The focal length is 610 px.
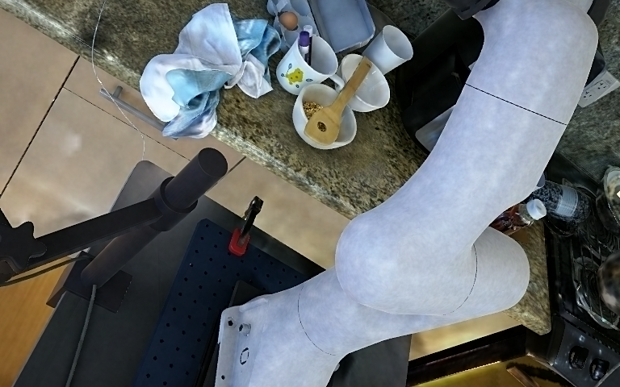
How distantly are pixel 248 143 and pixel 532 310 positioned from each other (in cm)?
75.2

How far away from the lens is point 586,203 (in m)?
1.482

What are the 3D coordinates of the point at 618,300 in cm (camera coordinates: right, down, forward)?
(71.4, 24.7, 140.9)

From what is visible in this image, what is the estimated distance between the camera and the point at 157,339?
83.8 cm

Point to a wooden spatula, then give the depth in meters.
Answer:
(331,112), 1.111 meters

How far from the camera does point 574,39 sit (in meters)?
0.565

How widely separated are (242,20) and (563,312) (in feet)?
3.137

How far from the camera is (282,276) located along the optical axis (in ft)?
3.329

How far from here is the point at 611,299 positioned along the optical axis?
56.22 inches

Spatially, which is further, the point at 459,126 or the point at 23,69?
the point at 23,69

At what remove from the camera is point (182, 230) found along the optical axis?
951 millimetres

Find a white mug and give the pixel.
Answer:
(298, 71)

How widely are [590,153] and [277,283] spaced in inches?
46.06

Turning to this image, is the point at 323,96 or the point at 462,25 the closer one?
the point at 323,96

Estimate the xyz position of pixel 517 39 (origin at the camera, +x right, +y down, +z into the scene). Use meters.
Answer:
(0.197, -0.146, 0.578)

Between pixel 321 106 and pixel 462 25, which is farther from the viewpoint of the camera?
pixel 462 25

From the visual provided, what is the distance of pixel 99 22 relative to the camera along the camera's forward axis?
97.2 centimetres

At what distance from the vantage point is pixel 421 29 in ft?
5.020

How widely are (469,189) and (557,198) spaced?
968mm
